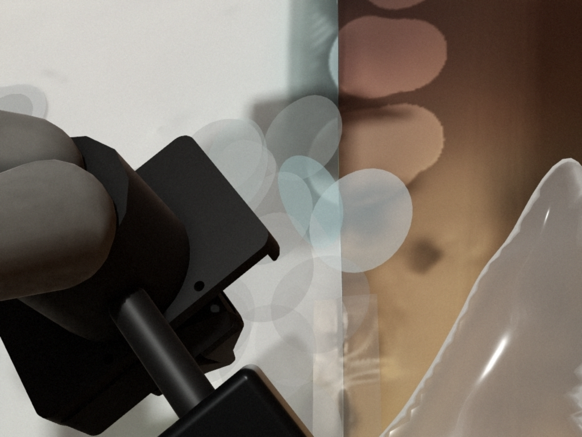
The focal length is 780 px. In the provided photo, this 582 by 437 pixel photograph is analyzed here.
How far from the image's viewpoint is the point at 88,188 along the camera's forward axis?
0.227 metres

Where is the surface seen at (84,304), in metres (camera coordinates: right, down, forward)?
(-0.065, 0.027, 0.247)

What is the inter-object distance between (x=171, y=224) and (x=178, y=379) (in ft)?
0.188

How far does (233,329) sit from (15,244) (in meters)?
0.109

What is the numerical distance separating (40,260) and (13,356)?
0.291ft

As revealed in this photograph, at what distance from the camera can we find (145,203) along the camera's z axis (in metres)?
0.253

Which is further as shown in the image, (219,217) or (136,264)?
(219,217)

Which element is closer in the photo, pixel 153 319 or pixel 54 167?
pixel 54 167

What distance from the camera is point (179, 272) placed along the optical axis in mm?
271

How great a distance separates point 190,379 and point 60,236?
2.33 inches

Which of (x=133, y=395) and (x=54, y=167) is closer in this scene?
(x=54, y=167)

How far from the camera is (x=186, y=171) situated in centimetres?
29.7

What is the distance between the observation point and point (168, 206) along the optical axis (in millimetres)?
292

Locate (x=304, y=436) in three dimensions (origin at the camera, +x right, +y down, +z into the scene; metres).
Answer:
(0.004, 0.064, 0.231)

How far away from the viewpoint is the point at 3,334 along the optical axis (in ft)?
0.950

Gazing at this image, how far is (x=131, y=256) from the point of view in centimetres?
24.6

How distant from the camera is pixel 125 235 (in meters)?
0.241
